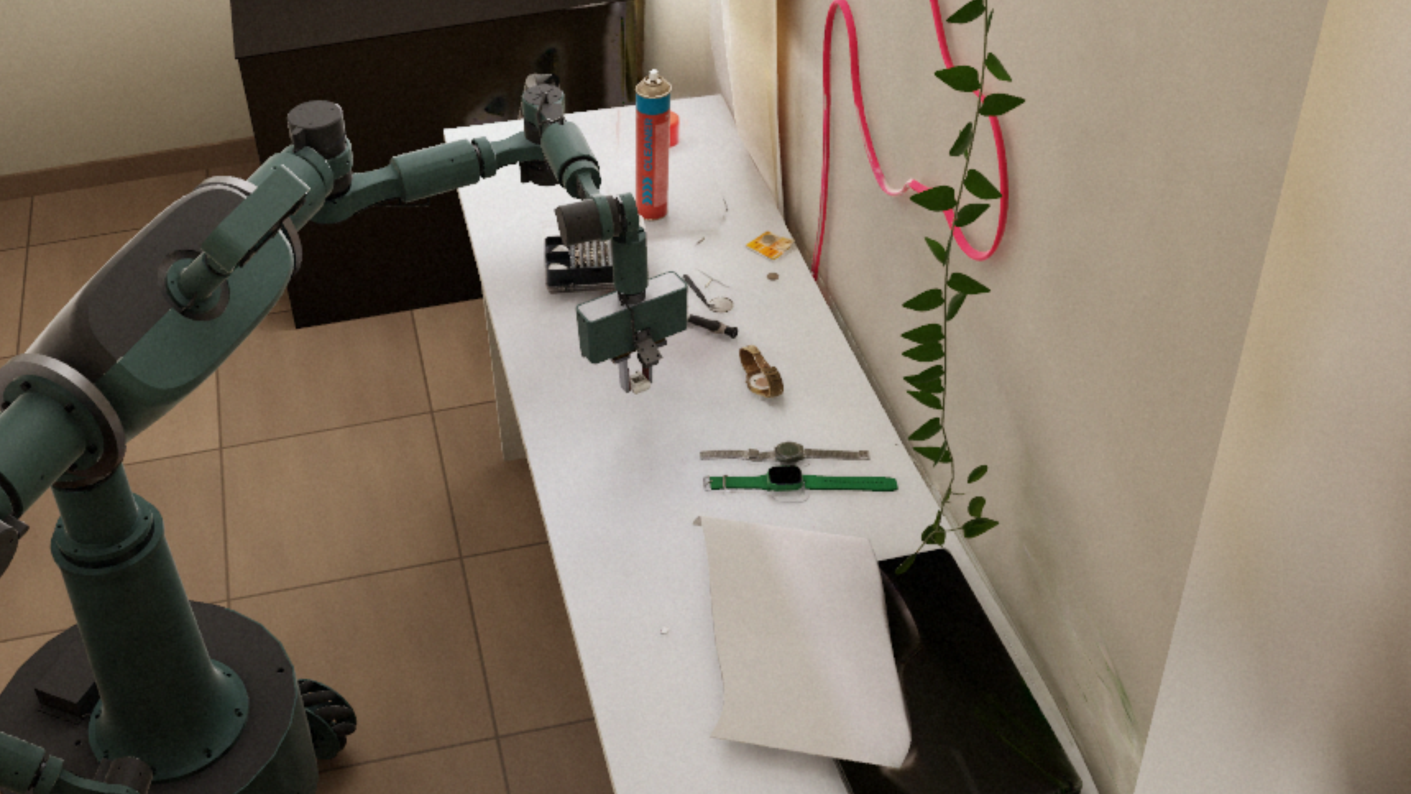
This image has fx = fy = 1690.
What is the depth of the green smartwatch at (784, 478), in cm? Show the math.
Real span: about 25.6 cm
Edge pixels: (703, 478), (894, 478)
Span in pixels = 894 - 703 = 191 px
Depth = focal length * real span / span in pixels = 1690 * 25.6 / 191 = 226.5 cm
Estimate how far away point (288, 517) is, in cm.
340.0
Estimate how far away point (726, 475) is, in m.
2.299
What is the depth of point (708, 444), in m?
2.356
